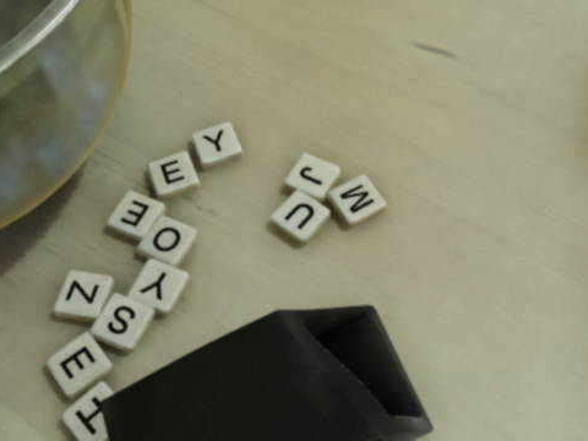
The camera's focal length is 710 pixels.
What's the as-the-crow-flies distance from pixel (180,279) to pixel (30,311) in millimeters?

From pixel (180,279) to pixel (30,311) it is 62 millimetres.

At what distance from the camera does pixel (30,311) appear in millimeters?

From the viewpoint of this photo, pixel (30,311) is 291 millimetres away.

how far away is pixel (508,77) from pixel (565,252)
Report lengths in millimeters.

Between pixel (565,252) and pixel (508,77), the distance is 97 millimetres.

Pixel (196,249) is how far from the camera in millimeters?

From the lens, pixel (196,249) is about 301 millimetres away.

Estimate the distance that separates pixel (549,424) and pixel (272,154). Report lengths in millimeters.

The distance of pixel (549,424) from pixel (272,154) is about 162 millimetres.

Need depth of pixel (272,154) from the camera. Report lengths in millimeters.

In this image, the depth of pixel (272,154) is roughly 324 millimetres.

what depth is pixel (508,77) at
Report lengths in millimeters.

In camera coordinates, pixel (508,77) has a depth of 339 millimetres.

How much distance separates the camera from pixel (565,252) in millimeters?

By my estimate, pixel (565,252) is 288 millimetres from the camera.

